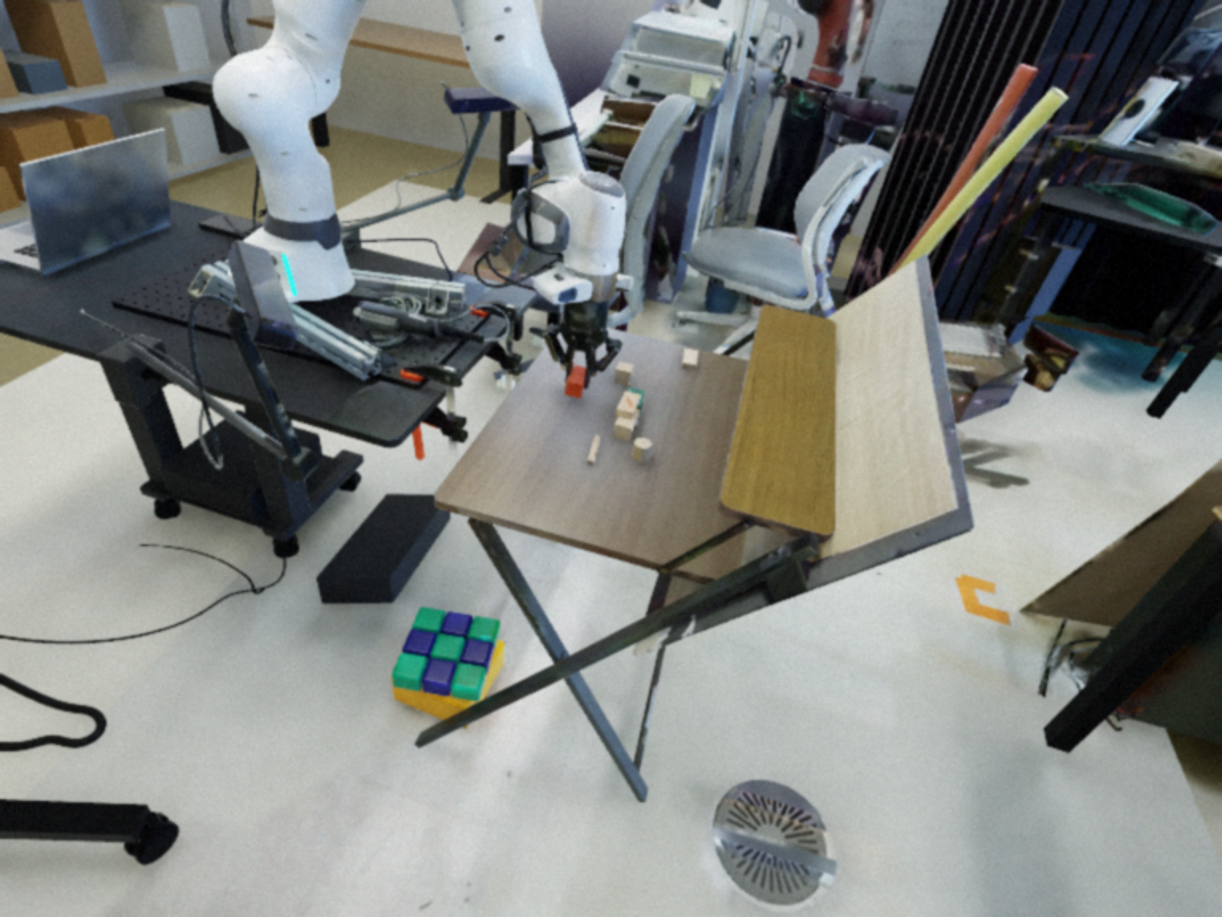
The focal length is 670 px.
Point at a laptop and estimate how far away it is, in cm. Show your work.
Position in the image: (81, 199)
Opposite edges: (71, 151), (97, 254)
Size in the image = √((97 − 71)² + (254 − 151)²) = 106 px
Real size ≈ 21.6 cm
Depth = focal length × real size ÷ size in the image = 670 × 21.6 ÷ 106 = 136.5 cm
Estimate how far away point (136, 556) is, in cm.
168.9
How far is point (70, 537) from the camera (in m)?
1.711
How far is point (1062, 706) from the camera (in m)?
1.672
